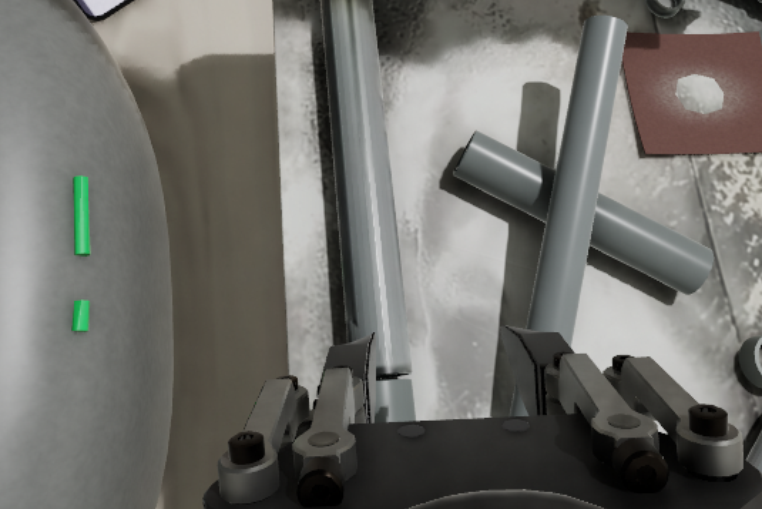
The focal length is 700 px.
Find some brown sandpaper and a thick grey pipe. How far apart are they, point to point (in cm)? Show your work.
Brown sandpaper: at (675, 129), depth ≈ 40.3 cm
Thick grey pipe: at (341, 24), depth ≈ 36.9 cm
Offset in the image plane ≈ 19.8 cm
Depth offset = 40.3 - 36.9 = 3.4 cm
Straight-line distance = √(offset in the image plane² + depth offset²) = √(19.8² + 3.4²) = 20.1 cm
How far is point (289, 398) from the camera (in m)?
0.149
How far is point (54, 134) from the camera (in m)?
0.370
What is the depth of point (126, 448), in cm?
36.4
